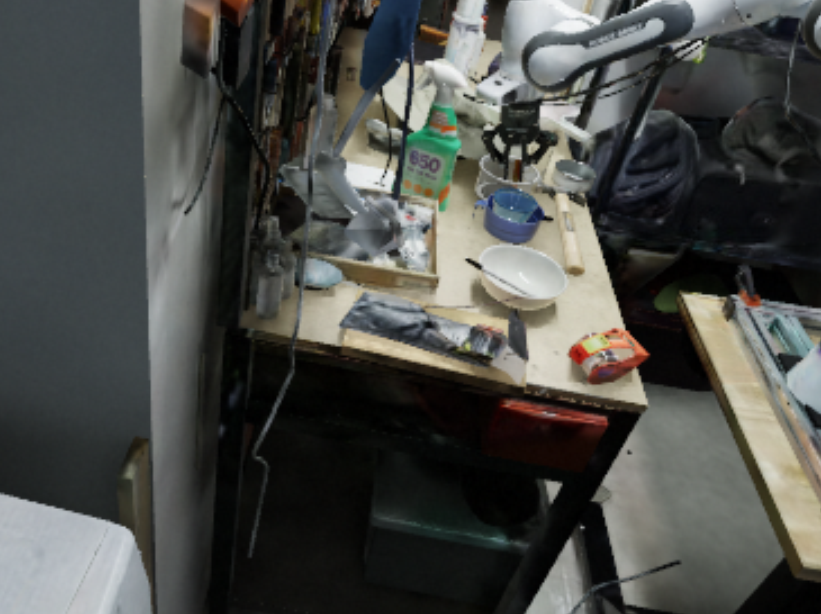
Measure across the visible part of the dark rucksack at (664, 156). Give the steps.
True size ≈ 29.8 cm
Edges: (639, 218), (681, 119)
Size in pixels = √((681 − 639)² + (218 − 119)²) = 108 px
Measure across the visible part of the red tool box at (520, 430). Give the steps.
True size ≈ 17.1 cm
Edges: (479, 423), (595, 445)
Size in pixels = √((595 − 479)² + (445 − 423)²) = 118 px
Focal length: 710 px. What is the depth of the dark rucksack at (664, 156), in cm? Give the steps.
Depth = focal length × true size / size in pixels = 710 × 29.8 / 108 = 195.9 cm
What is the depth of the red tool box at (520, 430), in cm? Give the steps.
Depth = focal length × true size / size in pixels = 710 × 17.1 / 118 = 102.9 cm
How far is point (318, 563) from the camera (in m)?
1.550
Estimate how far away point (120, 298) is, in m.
0.715
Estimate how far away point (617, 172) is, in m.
1.939
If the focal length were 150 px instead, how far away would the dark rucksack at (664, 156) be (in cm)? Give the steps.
Depth = focal length × true size / size in pixels = 150 × 29.8 / 108 = 41.4 cm
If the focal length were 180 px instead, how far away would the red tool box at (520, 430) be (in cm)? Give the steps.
Depth = focal length × true size / size in pixels = 180 × 17.1 / 118 = 26.1 cm
